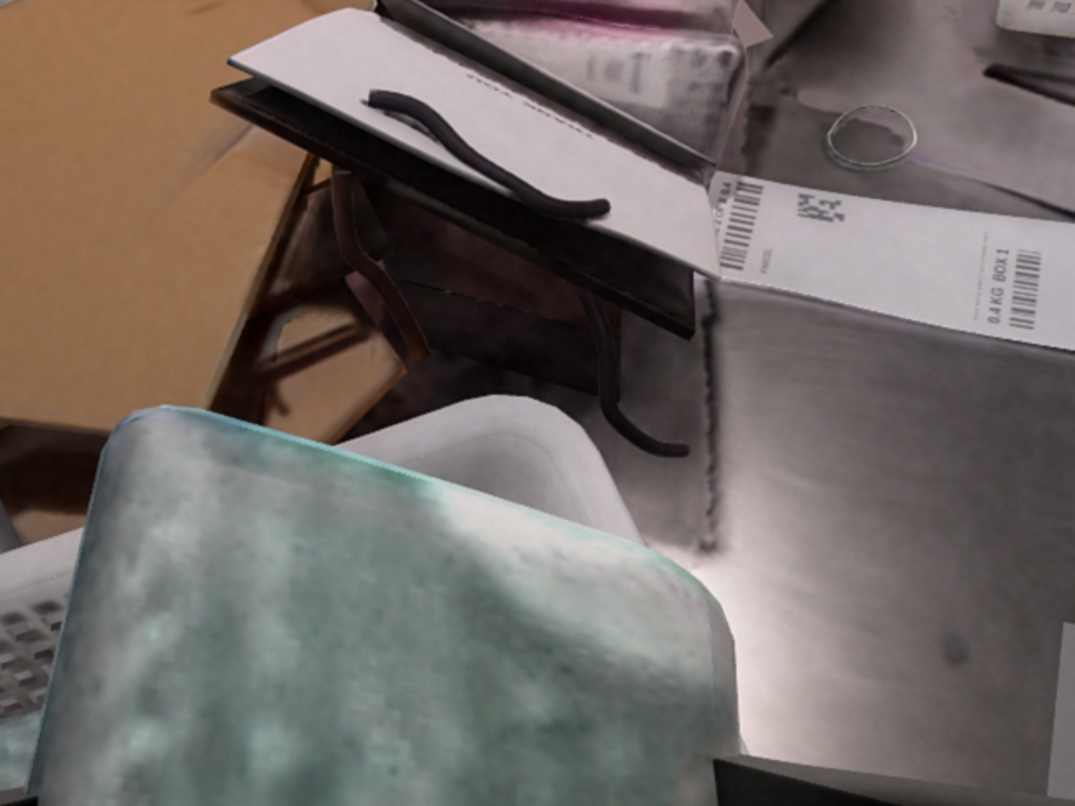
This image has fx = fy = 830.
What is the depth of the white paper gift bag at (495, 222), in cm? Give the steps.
Physical size ≈ 17.1 cm
Edge pixels: (235, 82), (695, 330)
Size in the image = sqrt((695 - 235)^2 + (330 - 82)^2) = 523 px
Distance from the camera = focal length * physical size / size in the image = 830 * 17.1 / 523 = 27.1 cm
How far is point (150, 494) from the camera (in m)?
0.092
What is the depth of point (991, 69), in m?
0.471
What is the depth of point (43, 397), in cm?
27.5
